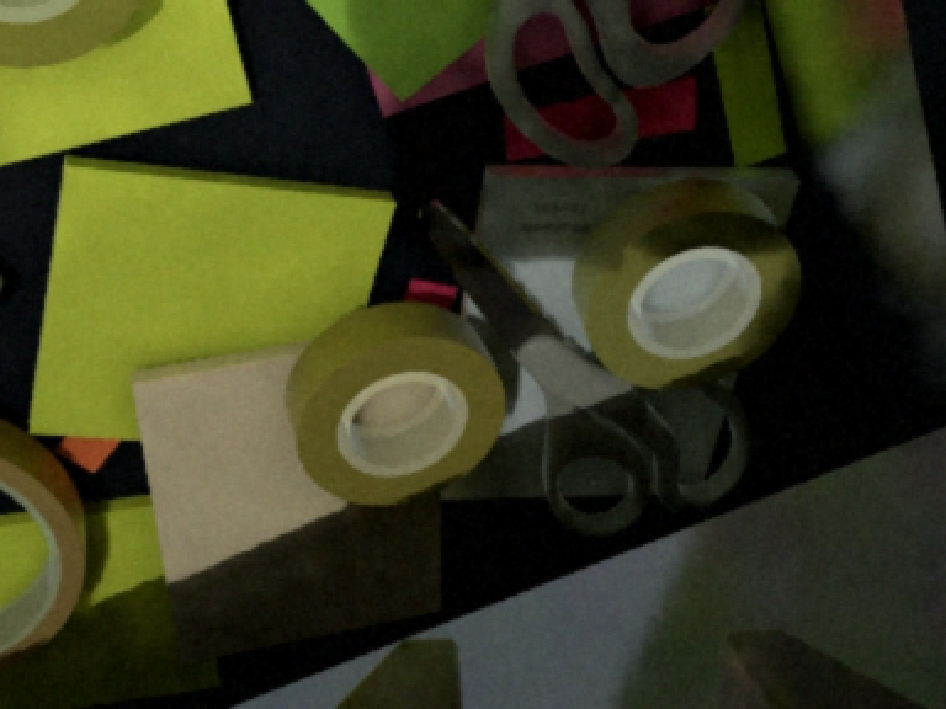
the small yellow tape roll at (x=631, y=230) width across = 52 mm
the grey scissors at (x=545, y=350) camera depth = 371 mm
